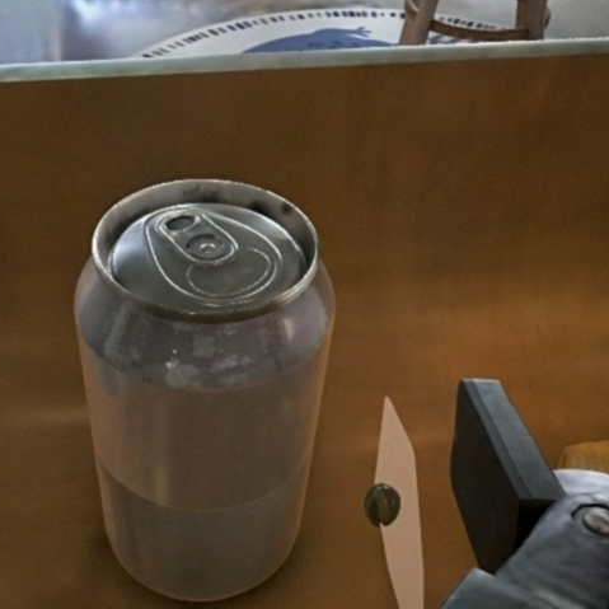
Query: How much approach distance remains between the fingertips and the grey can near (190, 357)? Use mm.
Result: 17 mm
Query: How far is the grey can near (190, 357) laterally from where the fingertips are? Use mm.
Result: Left by 7 mm
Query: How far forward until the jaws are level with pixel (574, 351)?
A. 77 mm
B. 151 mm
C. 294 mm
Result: B
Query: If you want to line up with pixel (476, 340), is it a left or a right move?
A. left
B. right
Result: B
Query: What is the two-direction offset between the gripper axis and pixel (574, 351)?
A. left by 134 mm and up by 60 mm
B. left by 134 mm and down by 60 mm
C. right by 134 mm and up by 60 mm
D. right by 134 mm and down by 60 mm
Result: D
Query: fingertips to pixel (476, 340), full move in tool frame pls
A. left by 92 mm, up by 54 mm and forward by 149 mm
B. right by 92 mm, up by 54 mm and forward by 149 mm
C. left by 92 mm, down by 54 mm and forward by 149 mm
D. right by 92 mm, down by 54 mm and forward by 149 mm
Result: D
